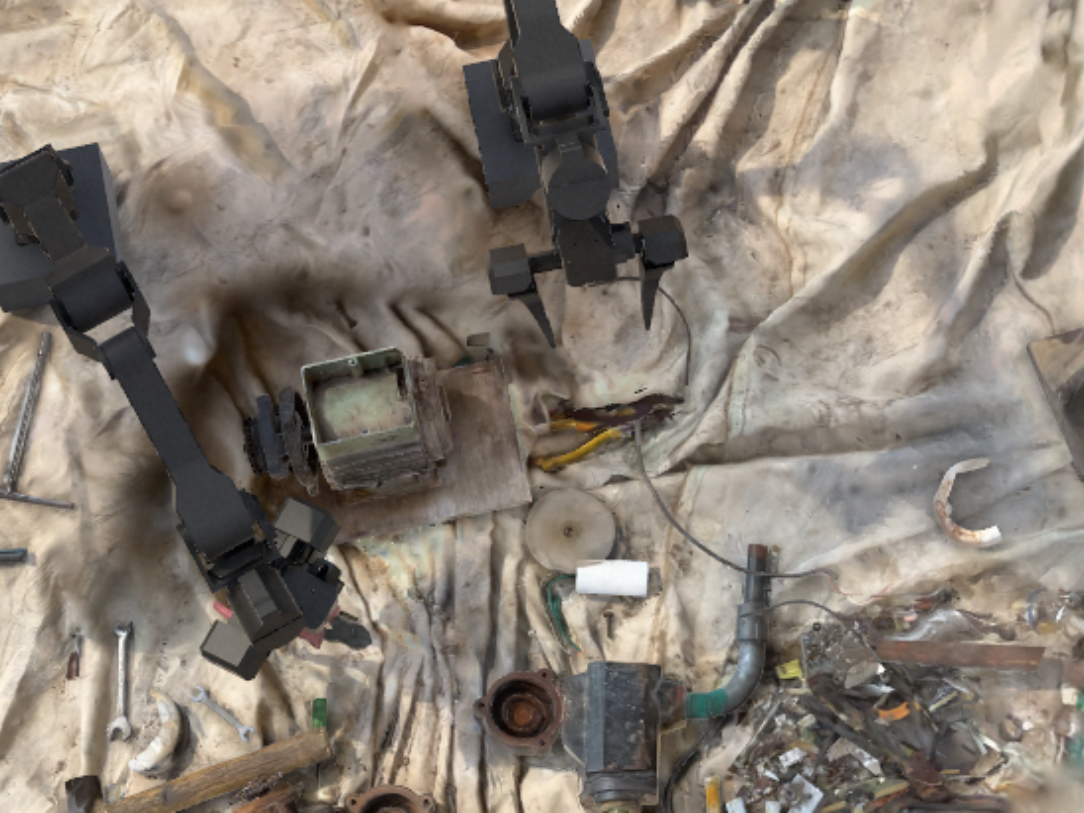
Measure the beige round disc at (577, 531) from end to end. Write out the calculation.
Real size ≈ 9.3 cm
Endpoints: (526, 531), (615, 531)
Size in the image = 615 - 526 = 89 px
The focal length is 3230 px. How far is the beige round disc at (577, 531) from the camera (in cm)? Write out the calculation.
Distance from the camera = focal length * real size / size in the image = 3230 * 9.3 / 89 = 337.5 cm
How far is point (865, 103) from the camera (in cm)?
348.2
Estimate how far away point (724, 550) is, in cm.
333.8
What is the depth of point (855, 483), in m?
3.346
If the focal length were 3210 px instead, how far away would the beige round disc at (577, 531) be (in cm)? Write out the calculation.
Distance from the camera = focal length * real size / size in the image = 3210 * 9.3 / 89 = 335.4 cm
